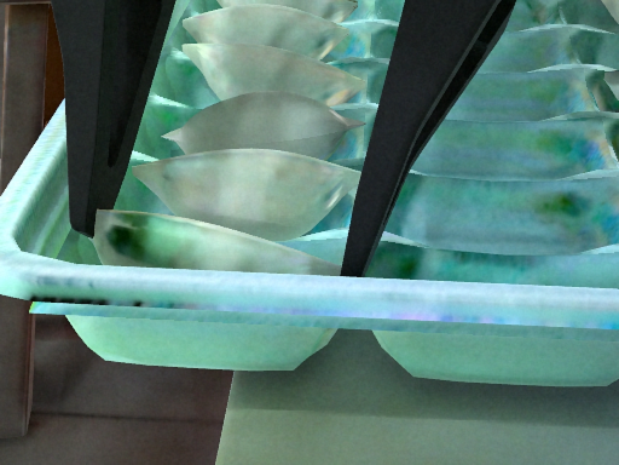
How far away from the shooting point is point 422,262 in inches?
9.27

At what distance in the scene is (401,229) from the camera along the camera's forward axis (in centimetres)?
26.5

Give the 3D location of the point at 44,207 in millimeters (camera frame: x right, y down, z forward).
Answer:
(-55, -5, 226)

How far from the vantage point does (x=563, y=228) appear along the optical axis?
265 mm

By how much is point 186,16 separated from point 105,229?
16.1 centimetres

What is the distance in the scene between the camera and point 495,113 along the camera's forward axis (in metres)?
0.327

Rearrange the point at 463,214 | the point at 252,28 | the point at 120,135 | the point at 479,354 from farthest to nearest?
the point at 252,28
the point at 463,214
the point at 120,135
the point at 479,354

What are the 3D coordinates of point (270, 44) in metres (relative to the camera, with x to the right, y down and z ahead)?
(-0.012, -0.058, 0.337)

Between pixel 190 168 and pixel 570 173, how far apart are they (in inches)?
4.22

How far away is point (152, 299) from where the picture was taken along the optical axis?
193 mm

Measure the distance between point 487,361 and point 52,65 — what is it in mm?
967

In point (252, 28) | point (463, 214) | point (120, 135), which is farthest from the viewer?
point (252, 28)

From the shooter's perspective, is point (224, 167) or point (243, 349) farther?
point (224, 167)

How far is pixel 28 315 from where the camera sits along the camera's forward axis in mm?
900

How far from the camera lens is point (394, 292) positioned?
0.190m

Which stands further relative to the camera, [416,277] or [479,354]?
[416,277]

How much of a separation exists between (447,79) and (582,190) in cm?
7.6

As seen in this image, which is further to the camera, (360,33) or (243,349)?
(360,33)

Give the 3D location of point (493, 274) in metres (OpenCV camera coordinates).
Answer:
(0.040, 0.009, 0.236)

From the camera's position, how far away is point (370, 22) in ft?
1.177

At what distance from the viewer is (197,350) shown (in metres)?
0.214

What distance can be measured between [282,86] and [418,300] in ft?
0.424

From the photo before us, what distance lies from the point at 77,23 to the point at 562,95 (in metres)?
0.166
